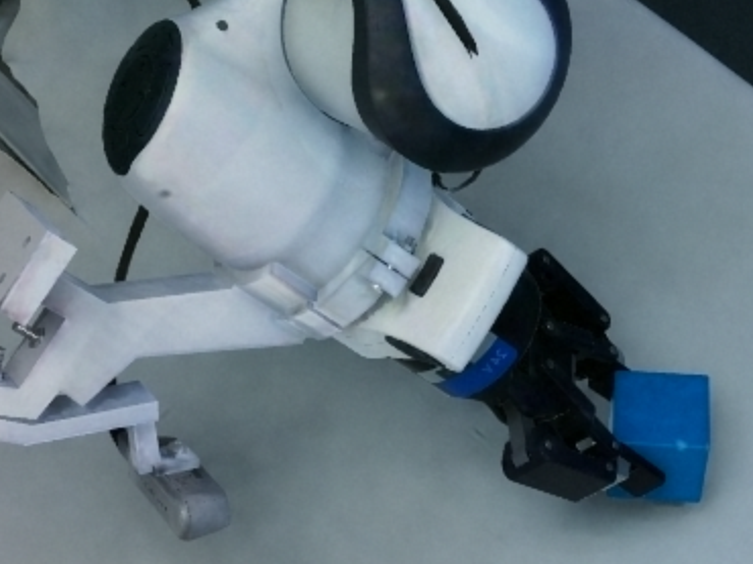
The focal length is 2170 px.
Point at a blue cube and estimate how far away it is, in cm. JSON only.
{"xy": [664, 412], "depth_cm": 113.7}
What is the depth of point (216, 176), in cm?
95.8
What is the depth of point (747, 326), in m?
1.24
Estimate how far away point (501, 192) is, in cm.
131.9
